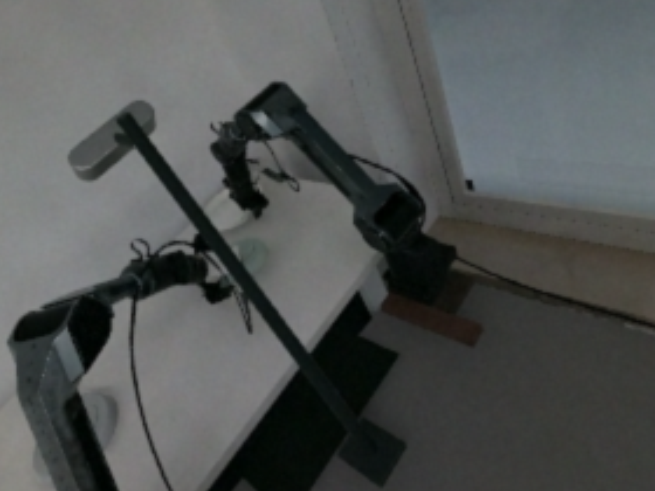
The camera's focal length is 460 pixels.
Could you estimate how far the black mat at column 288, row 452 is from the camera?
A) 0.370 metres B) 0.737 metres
B
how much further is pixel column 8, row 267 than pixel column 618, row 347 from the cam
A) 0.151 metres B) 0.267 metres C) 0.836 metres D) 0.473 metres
B
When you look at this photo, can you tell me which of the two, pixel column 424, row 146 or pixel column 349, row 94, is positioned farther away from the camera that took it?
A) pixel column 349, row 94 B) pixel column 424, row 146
B
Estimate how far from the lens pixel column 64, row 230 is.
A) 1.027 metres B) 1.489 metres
A
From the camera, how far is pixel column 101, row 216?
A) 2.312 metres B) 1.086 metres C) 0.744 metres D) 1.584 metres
B
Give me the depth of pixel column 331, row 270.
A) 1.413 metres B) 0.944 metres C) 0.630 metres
B
